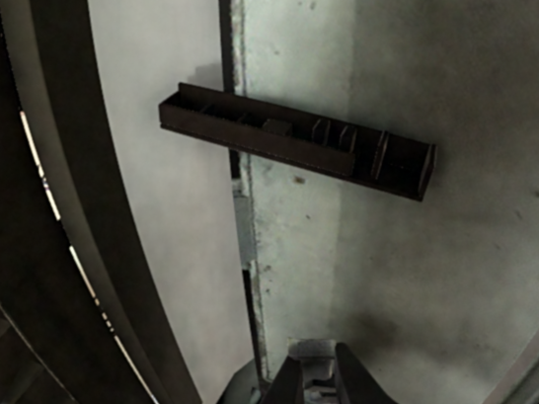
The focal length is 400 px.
1. What's the grasp width for the small black component at (x=414, y=158)? (Unit: cm)
Measured across, the small black component at (x=414, y=158) comes to 1.3 centimeters.
2. The small black component at (x=414, y=158) — depth? (Unit: cm)
The small black component at (x=414, y=158) appears at a camera distance of 8.6 centimeters.
